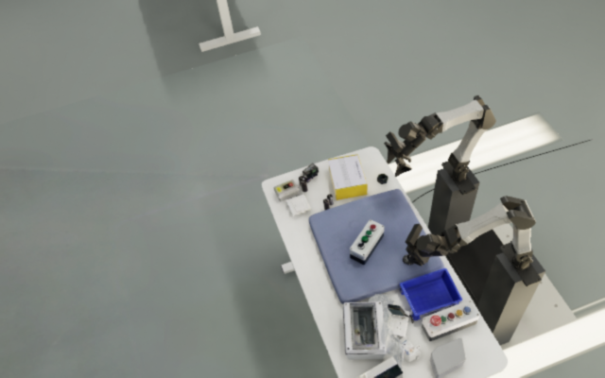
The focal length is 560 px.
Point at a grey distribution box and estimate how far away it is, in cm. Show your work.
Location: (369, 335)
Edge pixels: (363, 302), (365, 359)
Span in the image = √((365 − 363)² + (359 − 302)²) = 57 px
True span ≈ 20.5 cm
Depth = focal length × true span / span in the image = 560 × 20.5 / 57 = 201.4 cm
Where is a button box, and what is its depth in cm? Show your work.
Location: (364, 249)
Edge pixels: (354, 260), (378, 224)
Span in the image = √((378 − 354)² + (260 − 224)²) = 43 px
True span ≈ 18.3 cm
Depth = focal length × true span / span in the image = 560 × 18.3 / 43 = 238.3 cm
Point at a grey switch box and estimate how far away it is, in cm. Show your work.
Location: (286, 192)
Edge pixels: (276, 194), (297, 186)
Span in the image = √((297 − 276)² + (194 − 186)²) = 22 px
True span ≈ 10.7 cm
Depth = focal length × true span / span in the image = 560 × 10.7 / 22 = 272.4 cm
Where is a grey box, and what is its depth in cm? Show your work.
Location: (451, 356)
Edge pixels: (431, 365), (465, 352)
Span in the image = √((465 − 431)² + (365 − 352)²) = 36 px
True span ≈ 13.0 cm
Depth = focal length × true span / span in the image = 560 × 13.0 / 36 = 202.2 cm
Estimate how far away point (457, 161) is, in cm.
245.1
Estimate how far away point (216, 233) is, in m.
3.370
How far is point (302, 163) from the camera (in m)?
3.658
